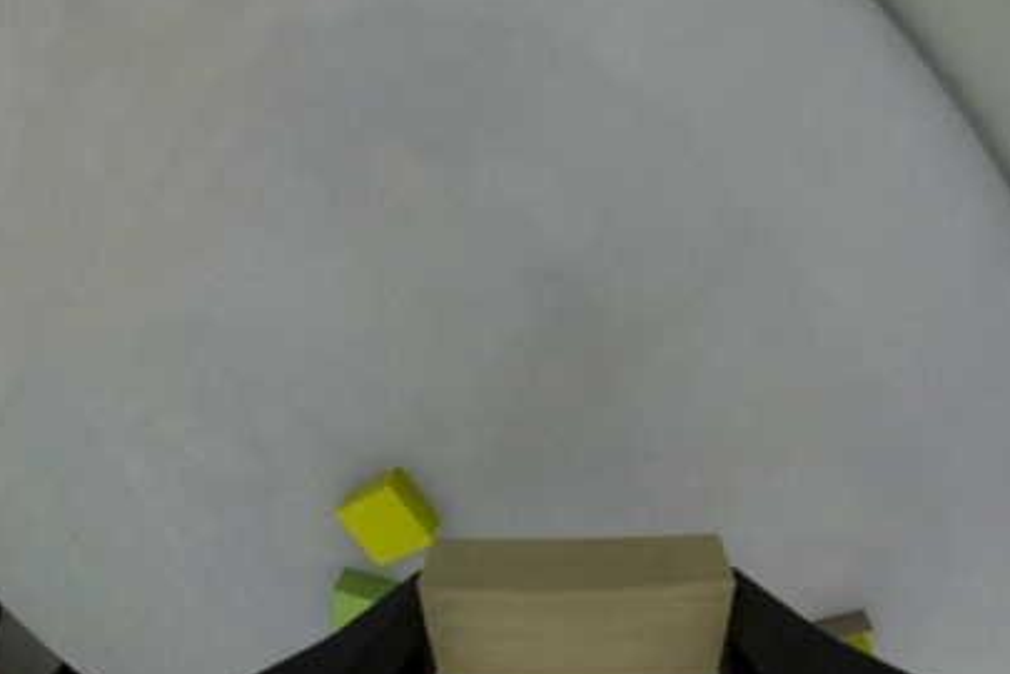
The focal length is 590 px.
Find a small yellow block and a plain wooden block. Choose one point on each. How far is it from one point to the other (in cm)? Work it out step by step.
Small yellow block: pixel (385, 530), depth ≈ 20.3 cm
Plain wooden block: pixel (574, 592), depth ≈ 9.7 cm
Difference in the image plane ≈ 7.3 cm
Depth difference = 20.3 - 9.7 = 10.6 cm
Straight-line distance = √(difference in the image plane² + depth difference²) = √(7.3² + 10.6²) = 12.9 cm
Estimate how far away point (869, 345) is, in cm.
19.2
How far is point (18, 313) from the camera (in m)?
0.181
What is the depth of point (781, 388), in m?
0.199
